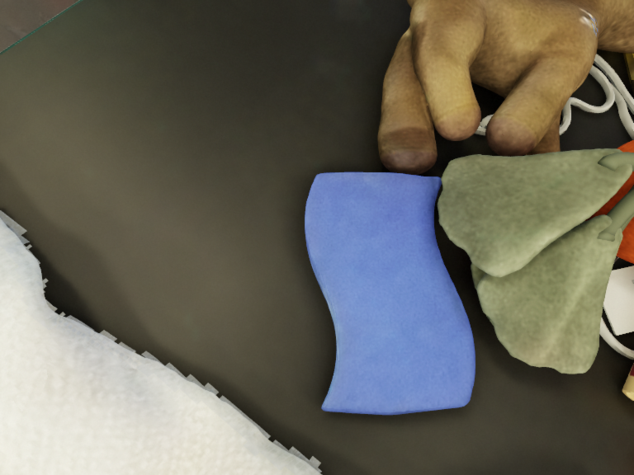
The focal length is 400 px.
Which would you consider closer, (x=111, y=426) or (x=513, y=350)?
(x=111, y=426)

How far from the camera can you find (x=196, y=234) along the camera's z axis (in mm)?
195

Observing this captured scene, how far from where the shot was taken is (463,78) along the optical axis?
19.8cm

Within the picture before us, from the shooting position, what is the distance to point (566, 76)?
20.4cm

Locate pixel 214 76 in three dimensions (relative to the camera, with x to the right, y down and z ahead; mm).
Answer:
(-58, -91, 223)

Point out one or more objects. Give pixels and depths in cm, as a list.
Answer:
- blue sponge [365, 218]: 19.2 cm
- white cord [621, 91]: 27.2 cm

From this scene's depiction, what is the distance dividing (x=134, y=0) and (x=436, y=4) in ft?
0.557

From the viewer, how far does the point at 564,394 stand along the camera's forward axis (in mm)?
203

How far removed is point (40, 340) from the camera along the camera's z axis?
0.448 ft

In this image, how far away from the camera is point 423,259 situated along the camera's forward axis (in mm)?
190

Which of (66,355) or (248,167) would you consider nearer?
(66,355)

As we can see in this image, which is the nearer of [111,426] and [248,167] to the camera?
[111,426]

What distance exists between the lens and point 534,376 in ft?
0.667

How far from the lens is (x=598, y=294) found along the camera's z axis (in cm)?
17.3

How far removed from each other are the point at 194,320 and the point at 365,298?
80 mm

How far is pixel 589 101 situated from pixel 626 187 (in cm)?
10.8

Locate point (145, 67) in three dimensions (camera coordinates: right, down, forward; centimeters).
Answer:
(-9.4, -9.4, 21.8)

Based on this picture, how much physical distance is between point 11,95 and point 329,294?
0.619ft
